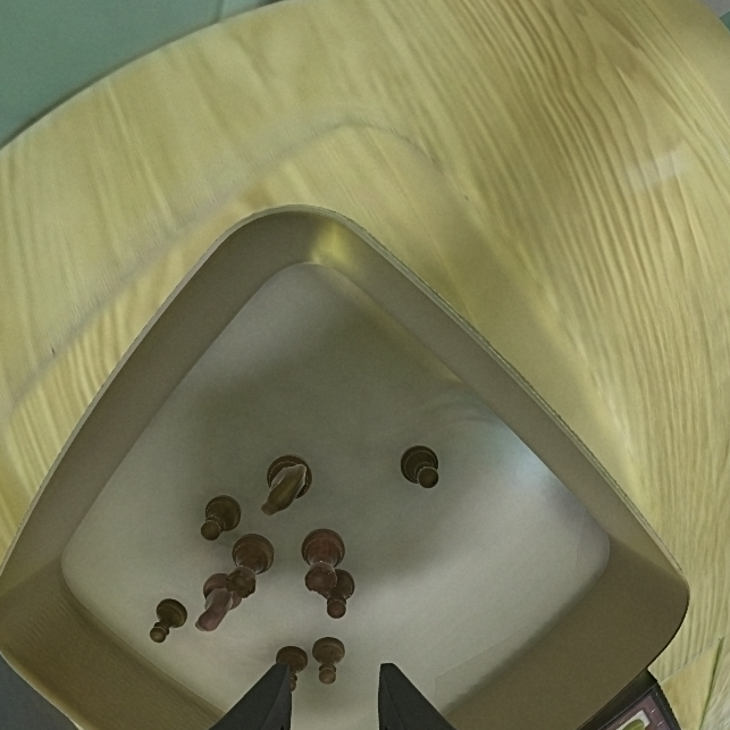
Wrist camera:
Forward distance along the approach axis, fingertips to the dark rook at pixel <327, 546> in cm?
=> Roughly 6 centimetres
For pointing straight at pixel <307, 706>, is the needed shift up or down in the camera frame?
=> Down
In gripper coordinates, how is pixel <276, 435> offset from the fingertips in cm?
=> Left 2 centimetres, up 5 centimetres, forward 6 centimetres
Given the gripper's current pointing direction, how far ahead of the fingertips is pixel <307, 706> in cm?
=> Roughly 6 centimetres
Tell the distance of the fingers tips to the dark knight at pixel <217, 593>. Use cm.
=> Roughly 7 centimetres
